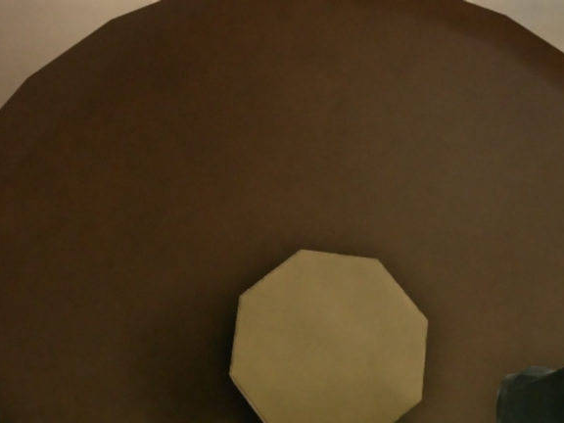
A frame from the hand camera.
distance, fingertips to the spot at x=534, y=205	2.2in
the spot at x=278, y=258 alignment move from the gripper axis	Right: 0.2in; down: 0.5in
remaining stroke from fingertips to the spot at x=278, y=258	1.5in
